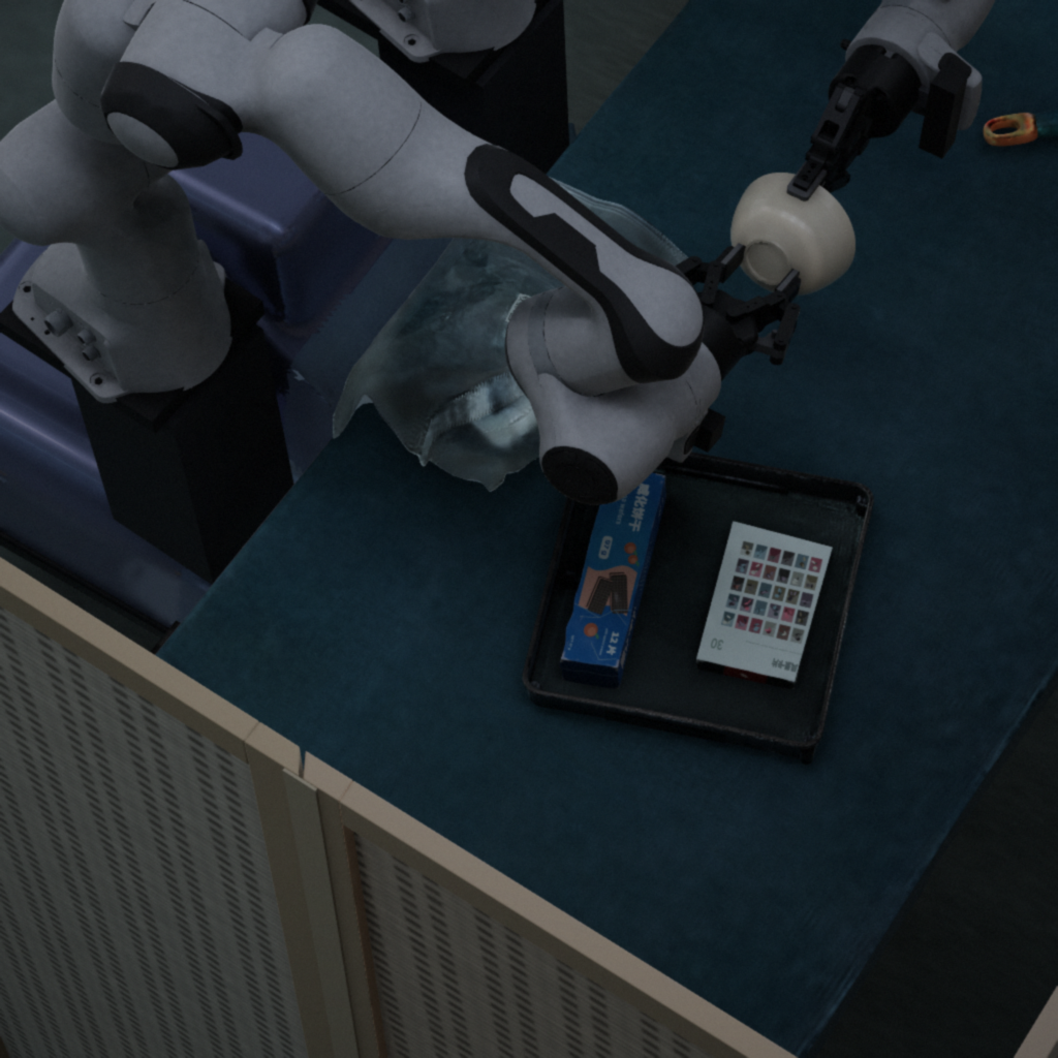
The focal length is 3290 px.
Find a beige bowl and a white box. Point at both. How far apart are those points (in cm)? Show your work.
Beige bowl: at (775, 225), depth ≈ 294.5 cm
White box: at (775, 611), depth ≈ 306.2 cm
Gap in the image plane ≈ 34.8 cm
Depth gap = 306.2 − 294.5 = 11.7 cm
Total distance = √(gap in the image plane² + depth gap²) = √(34.8² + 11.7²) = 36.7 cm
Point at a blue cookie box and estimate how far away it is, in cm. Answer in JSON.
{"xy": [591, 659], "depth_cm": 301.2}
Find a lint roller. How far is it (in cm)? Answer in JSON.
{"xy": [1025, 132], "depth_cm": 330.8}
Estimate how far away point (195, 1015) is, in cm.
258.0
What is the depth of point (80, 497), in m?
3.587
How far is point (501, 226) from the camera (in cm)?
261.6
